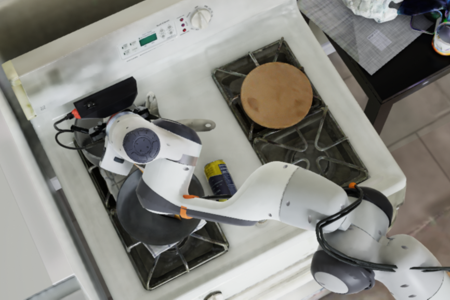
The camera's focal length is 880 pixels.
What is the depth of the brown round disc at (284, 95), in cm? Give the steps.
Actual size ≈ 18.1 cm
Opposite edges: (240, 95), (312, 95)
Size in pixels = 312 − 240 = 72 px
Depth = focal length × actual size ÷ size in pixels = 880 × 18.1 ÷ 72 = 221.2 cm
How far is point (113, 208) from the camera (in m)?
2.13
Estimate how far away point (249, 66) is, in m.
2.30
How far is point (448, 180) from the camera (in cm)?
311.9
